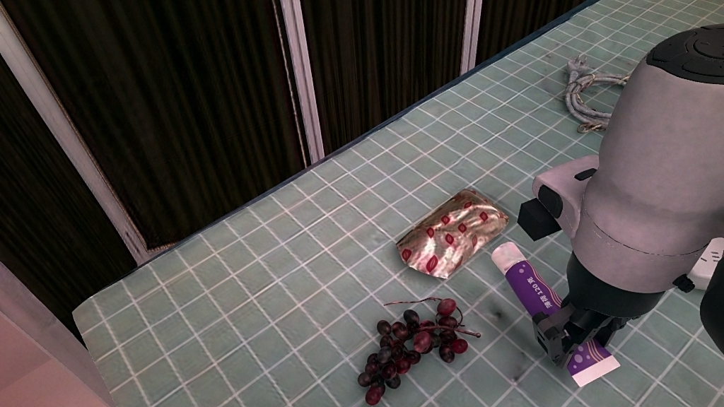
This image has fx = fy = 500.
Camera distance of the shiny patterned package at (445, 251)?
64.5 centimetres
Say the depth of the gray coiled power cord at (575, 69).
92.2 centimetres
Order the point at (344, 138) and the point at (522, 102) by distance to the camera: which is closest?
the point at (522, 102)
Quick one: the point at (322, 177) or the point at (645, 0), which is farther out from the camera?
the point at (645, 0)
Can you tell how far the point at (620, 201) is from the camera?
33.2 centimetres
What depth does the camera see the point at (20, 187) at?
78.3 centimetres
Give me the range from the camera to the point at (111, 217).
124.2 centimetres
